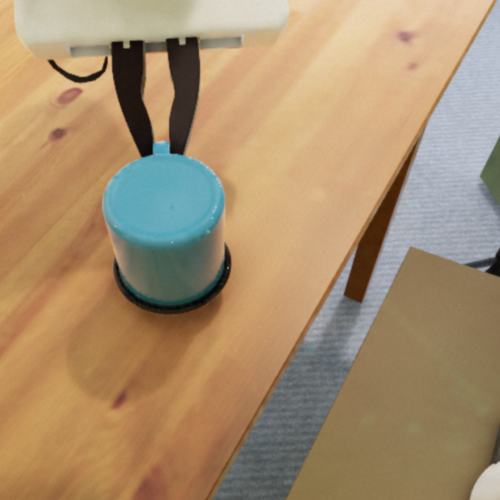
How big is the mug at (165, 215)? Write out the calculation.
True size ≈ 12.4 cm
Endpoints: (153, 144), (182, 312)
Apparent size = √((182 − 153)² + (312 − 144)²) = 170 px
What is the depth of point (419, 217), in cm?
143.2
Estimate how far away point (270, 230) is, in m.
0.470
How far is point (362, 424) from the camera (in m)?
0.541
